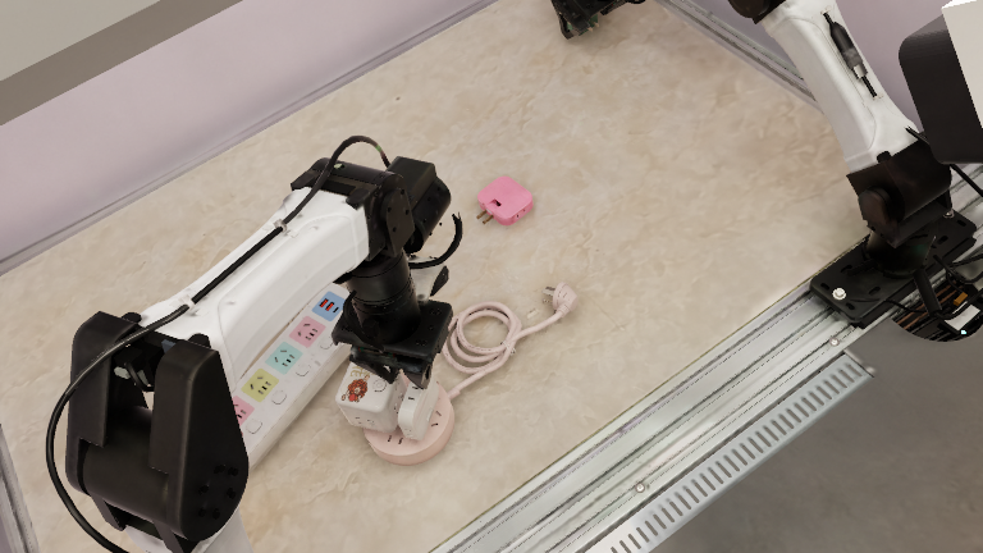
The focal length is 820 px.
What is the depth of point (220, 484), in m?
0.509
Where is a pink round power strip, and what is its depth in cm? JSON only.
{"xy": [415, 453], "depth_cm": 88.4}
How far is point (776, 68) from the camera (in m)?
1.198
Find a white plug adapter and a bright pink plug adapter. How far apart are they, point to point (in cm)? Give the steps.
White plug adapter: pixel (415, 398), depth ≈ 85.6 cm
Bright pink plug adapter: pixel (501, 208), depth ≈ 108.0 cm
Offset in the image plane ≈ 23.6 cm
Depth offset = 108.0 − 85.6 = 22.4 cm
Total distance = √(offset in the image plane² + depth offset²) = √(23.6² + 22.4²) = 32.5 cm
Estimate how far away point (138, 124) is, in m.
1.190
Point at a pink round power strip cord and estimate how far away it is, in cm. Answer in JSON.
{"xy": [565, 296], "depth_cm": 96.6}
